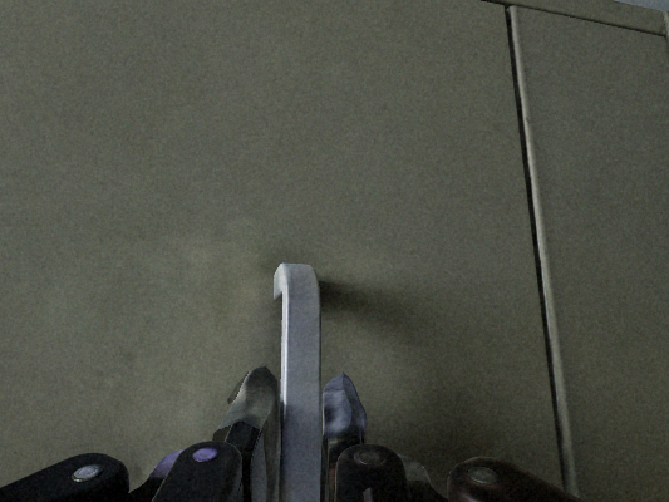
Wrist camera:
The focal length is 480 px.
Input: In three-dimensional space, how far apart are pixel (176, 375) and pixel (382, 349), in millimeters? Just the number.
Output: 64
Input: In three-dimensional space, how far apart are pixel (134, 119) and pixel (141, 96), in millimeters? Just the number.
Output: 9
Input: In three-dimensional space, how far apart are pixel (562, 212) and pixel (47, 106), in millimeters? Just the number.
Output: 186
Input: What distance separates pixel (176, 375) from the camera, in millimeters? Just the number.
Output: 137
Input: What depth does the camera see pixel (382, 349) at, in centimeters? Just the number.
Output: 15
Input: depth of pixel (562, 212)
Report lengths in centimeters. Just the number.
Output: 19
